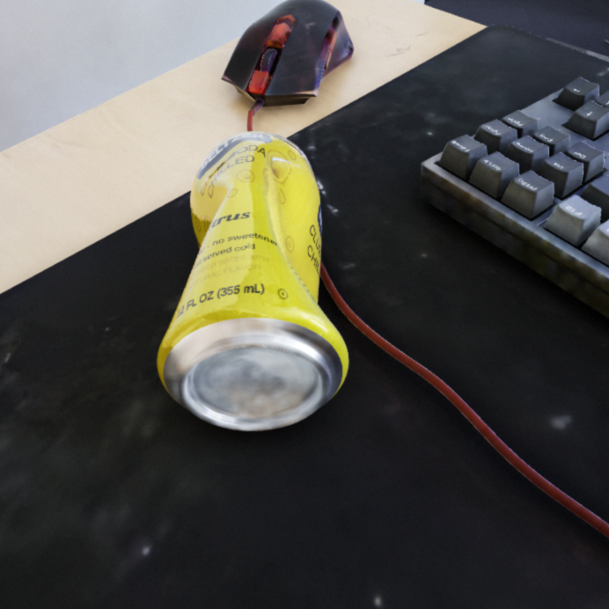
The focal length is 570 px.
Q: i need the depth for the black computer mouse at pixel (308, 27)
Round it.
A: 38 cm
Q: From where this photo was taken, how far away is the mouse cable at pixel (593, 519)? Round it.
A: 19 cm
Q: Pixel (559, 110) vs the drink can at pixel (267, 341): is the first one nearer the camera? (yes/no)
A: no
